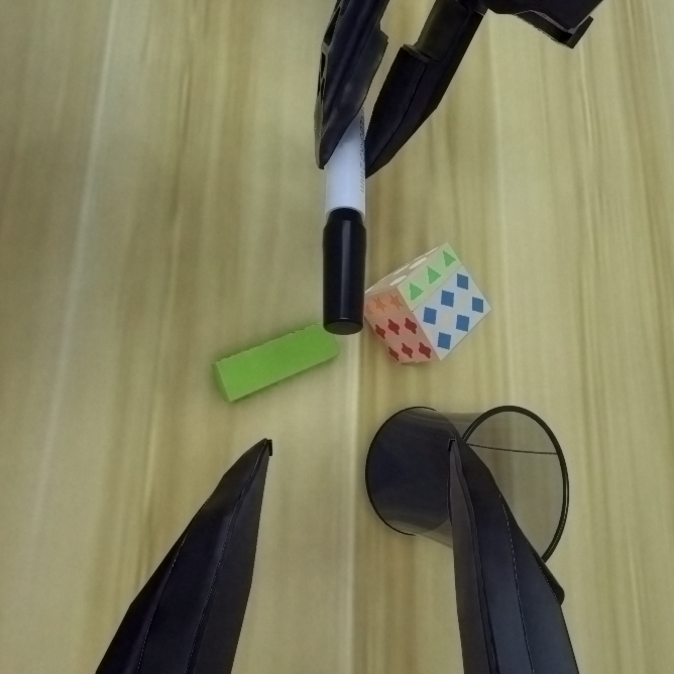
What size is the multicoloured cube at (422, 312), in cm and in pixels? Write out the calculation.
Actual size ≈ 7.5 cm
Edges: (380, 340), (472, 280)
Size in pixels = √((472 - 380)² + (340 - 280)²) = 110 px
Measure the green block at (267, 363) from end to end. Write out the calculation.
Actual size ≈ 7.4 cm
Edges: (218, 383), (334, 338)
Size in pixels = √((334 - 218)² + (383 - 338)²) = 124 px
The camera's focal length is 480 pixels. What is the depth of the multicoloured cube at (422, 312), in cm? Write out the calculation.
Distance from the camera = focal length × actual size / size in pixels = 480 × 7.5 / 110 = 32.7 cm
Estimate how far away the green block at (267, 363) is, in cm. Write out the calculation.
Distance from the camera = focal length × actual size / size in pixels = 480 × 7.4 / 124 = 28.6 cm
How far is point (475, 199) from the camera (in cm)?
41.5
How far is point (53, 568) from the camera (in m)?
0.227
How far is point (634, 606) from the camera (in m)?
0.420
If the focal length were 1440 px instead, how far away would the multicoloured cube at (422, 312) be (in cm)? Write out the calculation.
Distance from the camera = focal length × actual size / size in pixels = 1440 × 7.5 / 110 = 98.2 cm
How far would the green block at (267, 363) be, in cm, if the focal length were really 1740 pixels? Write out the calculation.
Distance from the camera = focal length × actual size / size in pixels = 1740 × 7.4 / 124 = 103.8 cm
